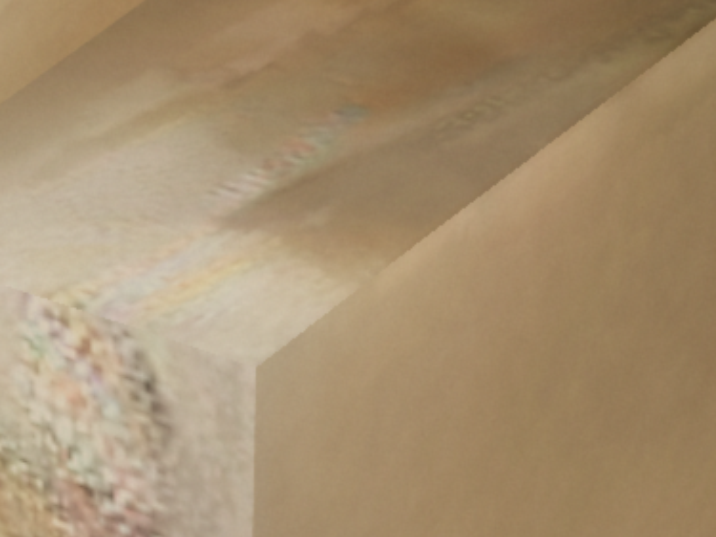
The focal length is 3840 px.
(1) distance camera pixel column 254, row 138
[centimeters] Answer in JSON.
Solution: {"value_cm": 51.2}
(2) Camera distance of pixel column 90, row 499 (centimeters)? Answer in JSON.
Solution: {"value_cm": 49.2}
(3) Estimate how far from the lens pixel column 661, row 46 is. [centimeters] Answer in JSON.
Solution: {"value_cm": 52.8}
